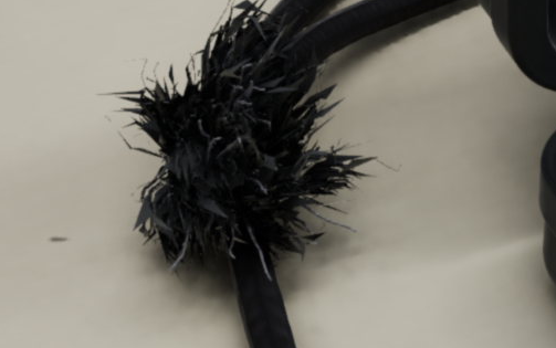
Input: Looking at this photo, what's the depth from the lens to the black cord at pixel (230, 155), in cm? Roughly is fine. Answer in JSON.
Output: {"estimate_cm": 38}
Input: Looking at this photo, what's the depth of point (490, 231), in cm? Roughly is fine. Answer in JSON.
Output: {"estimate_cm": 40}
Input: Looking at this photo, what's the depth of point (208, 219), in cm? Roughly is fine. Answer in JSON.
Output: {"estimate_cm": 37}
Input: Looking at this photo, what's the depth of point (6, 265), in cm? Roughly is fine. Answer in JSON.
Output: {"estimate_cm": 39}
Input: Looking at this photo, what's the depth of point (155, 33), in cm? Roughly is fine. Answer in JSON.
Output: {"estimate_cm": 45}
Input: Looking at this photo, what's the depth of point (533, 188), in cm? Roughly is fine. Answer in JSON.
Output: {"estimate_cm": 41}
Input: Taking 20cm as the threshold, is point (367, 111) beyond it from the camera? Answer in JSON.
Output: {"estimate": true}
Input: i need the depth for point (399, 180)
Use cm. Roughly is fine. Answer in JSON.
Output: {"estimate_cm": 41}
